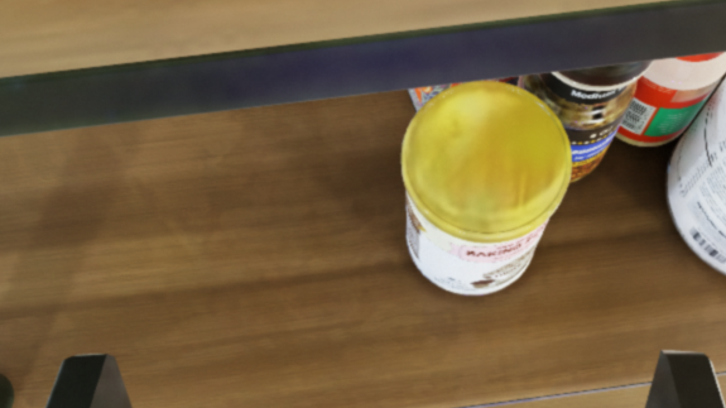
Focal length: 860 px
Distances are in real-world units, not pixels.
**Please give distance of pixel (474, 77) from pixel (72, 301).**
0.388 m

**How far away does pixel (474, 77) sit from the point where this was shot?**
0.095 m

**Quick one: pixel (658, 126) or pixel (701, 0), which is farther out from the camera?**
Pixel (658, 126)

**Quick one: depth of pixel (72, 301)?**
0.443 m

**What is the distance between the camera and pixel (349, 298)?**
0.436 m

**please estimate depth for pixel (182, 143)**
0.470 m

